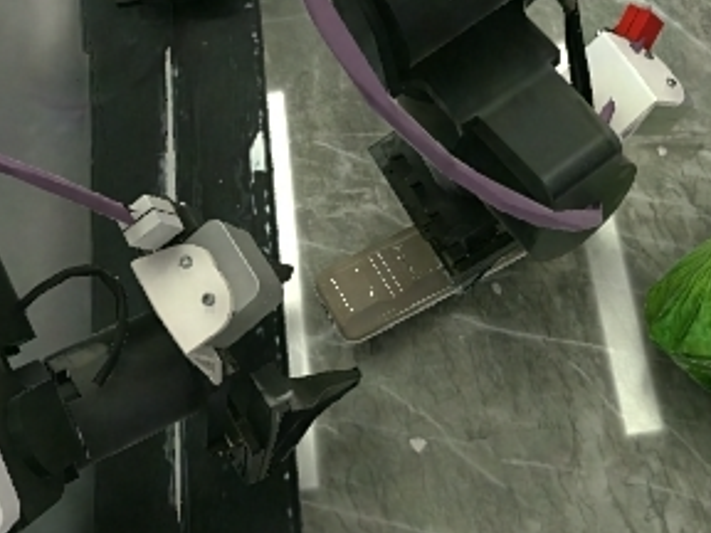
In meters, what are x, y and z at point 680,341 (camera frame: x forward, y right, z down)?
(0.506, 0.172, 0.040)

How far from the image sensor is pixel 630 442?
55.7 centimetres

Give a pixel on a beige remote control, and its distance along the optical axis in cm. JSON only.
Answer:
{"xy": [383, 275], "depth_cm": 58.8}

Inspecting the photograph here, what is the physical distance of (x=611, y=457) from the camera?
21.87 inches

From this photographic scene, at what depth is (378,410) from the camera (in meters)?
0.588

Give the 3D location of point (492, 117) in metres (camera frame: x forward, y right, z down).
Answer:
(0.378, 0.054, -0.058)

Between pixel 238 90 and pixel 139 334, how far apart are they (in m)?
0.253

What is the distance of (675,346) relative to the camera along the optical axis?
1.706ft

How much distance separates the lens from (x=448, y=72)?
0.388 m

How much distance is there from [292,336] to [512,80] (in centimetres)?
27.8

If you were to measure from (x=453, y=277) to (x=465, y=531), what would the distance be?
152 millimetres

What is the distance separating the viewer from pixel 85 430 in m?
0.467

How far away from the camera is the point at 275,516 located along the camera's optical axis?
57.4 cm

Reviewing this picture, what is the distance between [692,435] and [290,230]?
0.280m

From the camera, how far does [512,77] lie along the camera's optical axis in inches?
15.06
